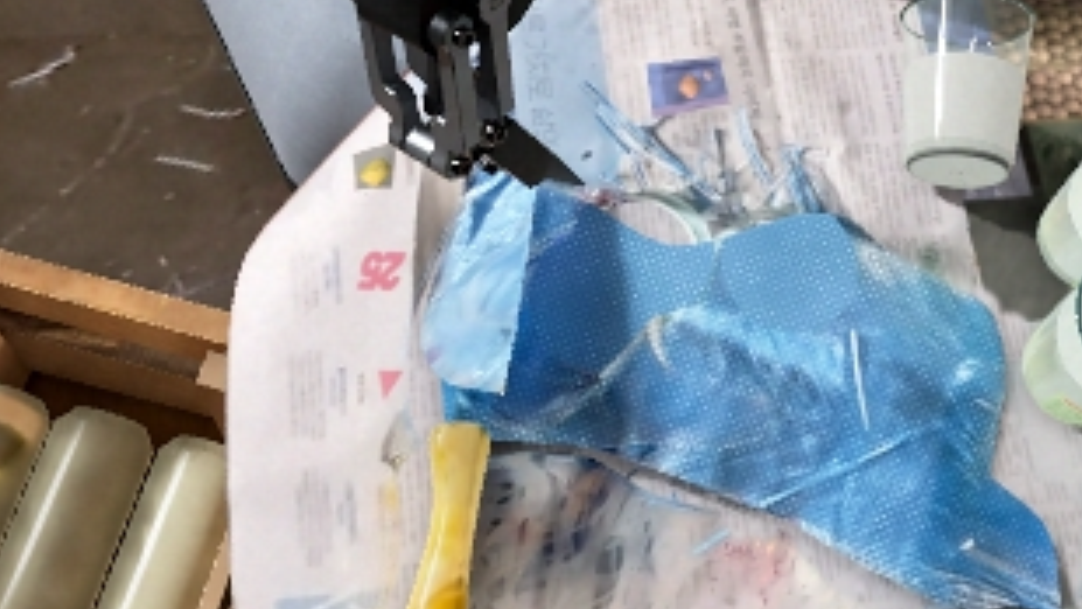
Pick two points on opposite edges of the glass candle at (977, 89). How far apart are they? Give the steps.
Physical size ≈ 6.0 cm
Edges: (904, 89), (1025, 89)
Size in pixels = 1025 - 904 = 121 px
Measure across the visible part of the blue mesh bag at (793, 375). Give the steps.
Physical size ≈ 28.0 cm
Edges: (445, 241), (993, 453)
Size in pixels = sqrt((993 - 445)^2 + (453 - 241)^2) = 588 px
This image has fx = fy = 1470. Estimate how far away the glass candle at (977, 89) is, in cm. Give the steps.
Distance = focal length * physical size / size in pixels = 1470 * 6.0 / 121 = 72.9 cm
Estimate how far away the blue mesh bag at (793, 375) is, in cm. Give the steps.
Distance = focal length * physical size / size in pixels = 1470 * 28.0 / 588 = 70.0 cm
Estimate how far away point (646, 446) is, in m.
0.667
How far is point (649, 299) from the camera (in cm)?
70.2
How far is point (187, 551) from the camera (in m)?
1.168
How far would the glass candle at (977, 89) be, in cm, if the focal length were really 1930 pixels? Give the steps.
Distance = focal length * physical size / size in pixels = 1930 * 6.0 / 121 = 95.7 cm
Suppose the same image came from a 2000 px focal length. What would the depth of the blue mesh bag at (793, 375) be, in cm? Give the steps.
Distance = focal length * physical size / size in pixels = 2000 * 28.0 / 588 = 95.2 cm
